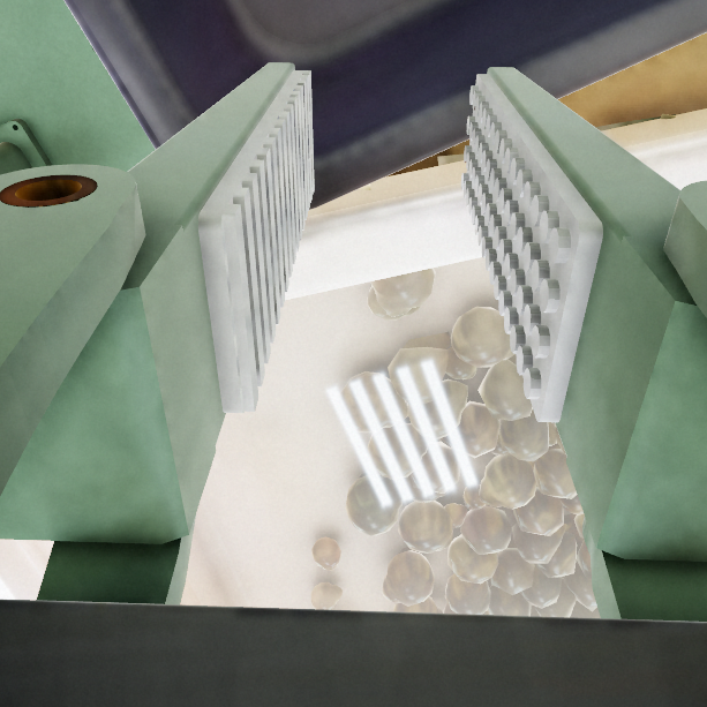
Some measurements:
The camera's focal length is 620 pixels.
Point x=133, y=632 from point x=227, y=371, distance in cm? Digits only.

4.1

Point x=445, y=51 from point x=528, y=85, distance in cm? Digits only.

9.6

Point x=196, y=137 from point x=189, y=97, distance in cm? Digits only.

10.6

